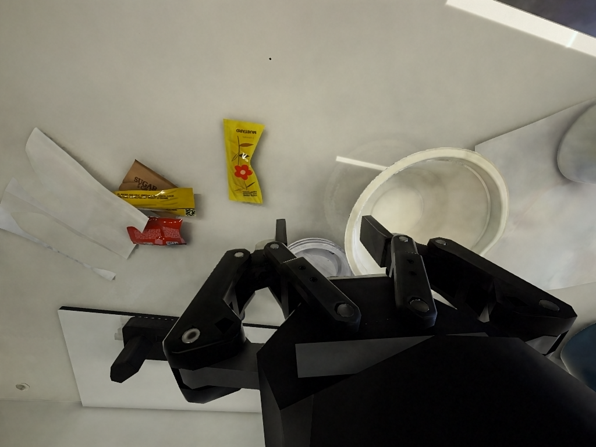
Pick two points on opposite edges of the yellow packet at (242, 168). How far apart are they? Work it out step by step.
Physical span ≈ 7.6 cm
Opposite edges: (241, 201), (244, 121)
Span in pixels = √((244 - 241)² + (201 - 121)²) = 80 px
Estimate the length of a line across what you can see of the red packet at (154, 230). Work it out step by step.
Physical span ≈ 5.5 cm
Opposite edges: (127, 230), (179, 230)
Span in pixels = 179 - 127 = 52 px
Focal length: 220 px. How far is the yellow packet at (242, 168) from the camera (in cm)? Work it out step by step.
Depth = focal length × physical span / span in pixels = 220 × 7.6 / 80 = 20.9 cm
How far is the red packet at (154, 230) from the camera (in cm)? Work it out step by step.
Depth = focal length × physical span / span in pixels = 220 × 5.5 / 52 = 23.3 cm
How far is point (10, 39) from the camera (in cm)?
17.4
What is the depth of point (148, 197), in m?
0.211
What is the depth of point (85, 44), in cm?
17.9
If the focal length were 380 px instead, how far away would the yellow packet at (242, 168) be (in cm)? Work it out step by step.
Depth = focal length × physical span / span in pixels = 380 × 7.6 / 80 = 36.1 cm
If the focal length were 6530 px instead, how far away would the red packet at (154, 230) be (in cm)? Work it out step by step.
Depth = focal length × physical span / span in pixels = 6530 × 5.5 / 52 = 690.7 cm
